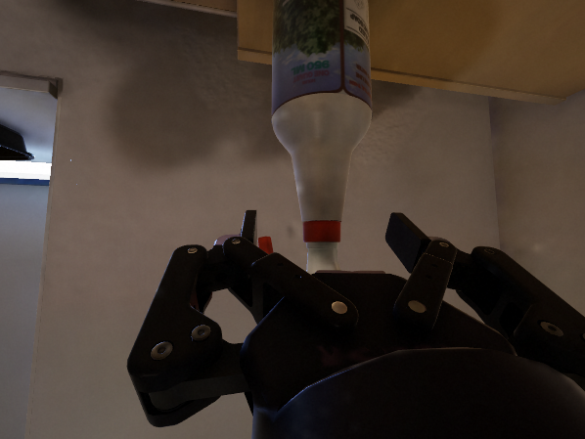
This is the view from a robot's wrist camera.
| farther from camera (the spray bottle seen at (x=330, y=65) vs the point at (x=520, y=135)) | point at (x=520, y=135) |
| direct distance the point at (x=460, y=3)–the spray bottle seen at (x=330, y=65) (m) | 0.203 |
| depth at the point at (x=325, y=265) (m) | 0.195 |
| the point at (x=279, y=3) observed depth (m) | 0.205 |
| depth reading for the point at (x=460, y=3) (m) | 0.261 |
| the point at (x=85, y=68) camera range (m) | 0.363 |
